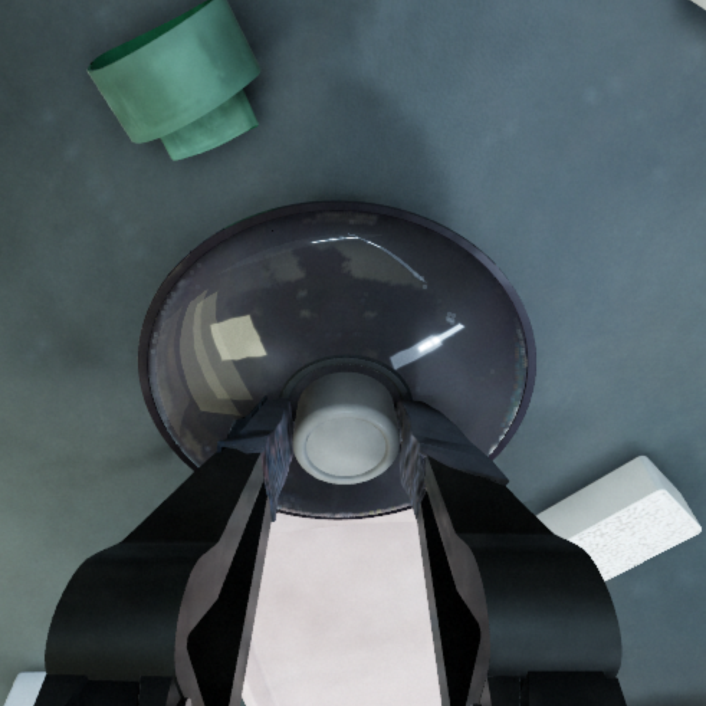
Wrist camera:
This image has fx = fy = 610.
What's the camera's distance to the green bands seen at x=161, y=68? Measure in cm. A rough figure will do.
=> approx. 15 centimeters
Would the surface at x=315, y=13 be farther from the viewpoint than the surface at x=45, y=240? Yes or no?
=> no
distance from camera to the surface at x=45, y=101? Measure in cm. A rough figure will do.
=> approx. 18 centimeters
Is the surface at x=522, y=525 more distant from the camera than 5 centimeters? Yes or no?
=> yes
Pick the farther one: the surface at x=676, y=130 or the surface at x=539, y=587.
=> the surface at x=676, y=130
